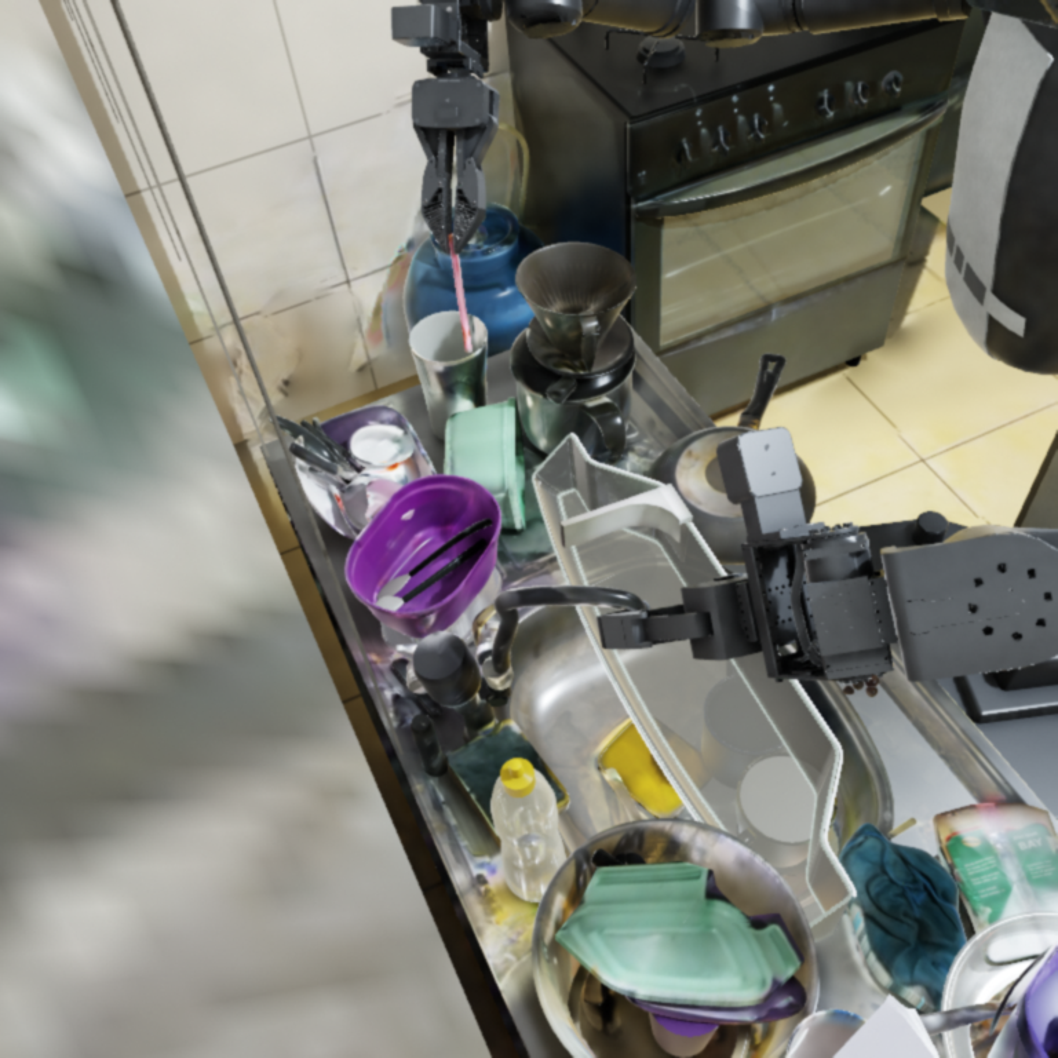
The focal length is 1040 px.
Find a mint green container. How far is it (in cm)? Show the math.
Location: (674, 903)
Edges: (589, 884), (769, 997)
Size in pixels = sqrt((769 - 589)**2 + (997 - 884)**2) = 213 px
Physical size ~ 17.0 cm
Distance from the camera = focal length * physical size / size in pixels = 1040 * 17.0 / 213 = 83.0 cm
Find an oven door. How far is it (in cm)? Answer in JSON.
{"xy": [718, 270], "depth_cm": 203.9}
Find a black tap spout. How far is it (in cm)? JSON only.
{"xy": [588, 594], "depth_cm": 89.4}
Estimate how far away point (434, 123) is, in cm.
107.7
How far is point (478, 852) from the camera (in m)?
1.023
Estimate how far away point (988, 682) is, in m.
1.628
